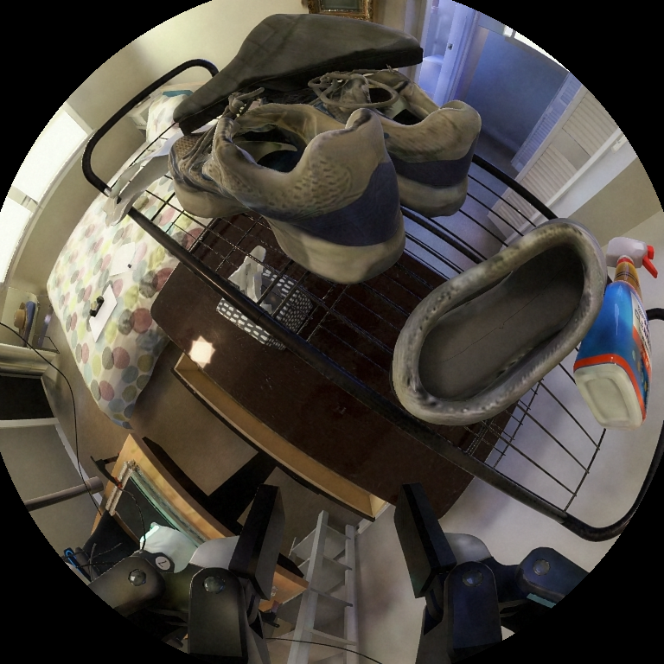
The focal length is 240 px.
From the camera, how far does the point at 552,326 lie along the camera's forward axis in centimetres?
15.0

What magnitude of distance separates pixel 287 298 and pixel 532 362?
0.584ft

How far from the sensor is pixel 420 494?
2.52 inches

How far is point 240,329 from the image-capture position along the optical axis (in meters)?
0.505

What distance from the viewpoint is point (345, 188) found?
0.325ft

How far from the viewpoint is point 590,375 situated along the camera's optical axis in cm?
11.9

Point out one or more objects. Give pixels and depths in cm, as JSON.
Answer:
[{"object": "flat white rectangular sheet", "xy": [94, 324], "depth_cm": 94.3}, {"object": "white paper sheet", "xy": [119, 264], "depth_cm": 98.6}, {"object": "spray cleaner bottle", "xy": [601, 384], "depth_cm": 11.4}, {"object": "grey slipper", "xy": [503, 331], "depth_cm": 15.3}]

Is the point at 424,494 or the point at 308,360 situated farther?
the point at 308,360

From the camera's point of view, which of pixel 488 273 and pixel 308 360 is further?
pixel 308 360

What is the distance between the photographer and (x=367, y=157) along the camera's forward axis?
0.088m

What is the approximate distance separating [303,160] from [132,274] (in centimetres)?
138.4

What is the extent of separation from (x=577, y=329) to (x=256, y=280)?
305 millimetres

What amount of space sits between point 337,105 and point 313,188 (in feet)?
0.298

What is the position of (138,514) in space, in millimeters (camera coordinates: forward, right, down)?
(365, -513, 485)

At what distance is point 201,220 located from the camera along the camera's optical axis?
1008mm

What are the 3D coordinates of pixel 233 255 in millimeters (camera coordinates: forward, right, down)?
(536, -237, -185)

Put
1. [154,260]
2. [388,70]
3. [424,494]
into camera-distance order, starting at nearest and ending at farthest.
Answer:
[424,494]
[388,70]
[154,260]

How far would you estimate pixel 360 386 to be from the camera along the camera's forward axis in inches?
6.40
